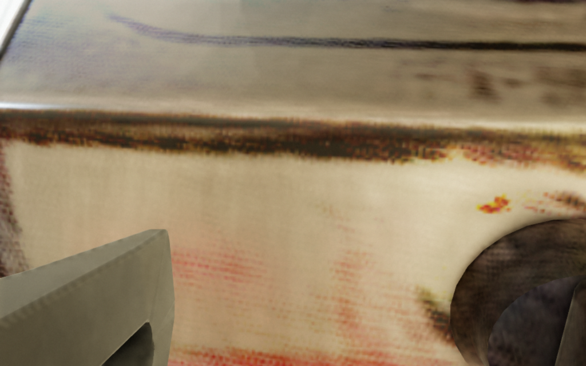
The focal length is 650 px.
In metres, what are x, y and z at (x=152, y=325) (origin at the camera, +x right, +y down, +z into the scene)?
(-0.018, 0.018, 0.082)

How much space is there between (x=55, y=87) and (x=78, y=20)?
0.03m

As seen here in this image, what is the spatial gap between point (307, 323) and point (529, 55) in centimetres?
9.1

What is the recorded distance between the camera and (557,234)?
15.6 centimetres

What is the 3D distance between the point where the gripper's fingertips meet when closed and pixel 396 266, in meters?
0.07

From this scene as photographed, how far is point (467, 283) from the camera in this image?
0.540ft

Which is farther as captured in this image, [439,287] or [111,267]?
[439,287]

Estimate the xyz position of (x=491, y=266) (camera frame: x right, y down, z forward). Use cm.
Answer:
(4.9, 2.1, 16.1)

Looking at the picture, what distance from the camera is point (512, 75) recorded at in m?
0.16

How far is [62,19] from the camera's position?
0.587 feet

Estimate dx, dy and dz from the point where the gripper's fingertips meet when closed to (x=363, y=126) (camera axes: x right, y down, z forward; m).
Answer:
(0.003, -0.025, 0.060)

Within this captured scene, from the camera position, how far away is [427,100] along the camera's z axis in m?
0.16

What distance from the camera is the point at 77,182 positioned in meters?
0.16

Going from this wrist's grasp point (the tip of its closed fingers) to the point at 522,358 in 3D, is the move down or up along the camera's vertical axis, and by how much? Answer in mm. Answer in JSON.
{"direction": "down", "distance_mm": 31}

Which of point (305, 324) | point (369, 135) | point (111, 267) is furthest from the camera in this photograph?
point (305, 324)

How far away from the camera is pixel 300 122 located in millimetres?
154

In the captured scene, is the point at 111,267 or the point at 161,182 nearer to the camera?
the point at 111,267

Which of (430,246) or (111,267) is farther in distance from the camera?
(430,246)

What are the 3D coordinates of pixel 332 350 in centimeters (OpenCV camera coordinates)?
(1.1, 4.6, 17.8)

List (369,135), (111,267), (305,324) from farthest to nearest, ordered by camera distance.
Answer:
(305,324)
(369,135)
(111,267)

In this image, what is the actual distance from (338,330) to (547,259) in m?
0.06

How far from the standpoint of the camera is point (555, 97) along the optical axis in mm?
156

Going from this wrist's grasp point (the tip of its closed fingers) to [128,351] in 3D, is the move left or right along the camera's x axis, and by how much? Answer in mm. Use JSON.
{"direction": "left", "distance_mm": 35}

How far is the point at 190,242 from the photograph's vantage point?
167 mm
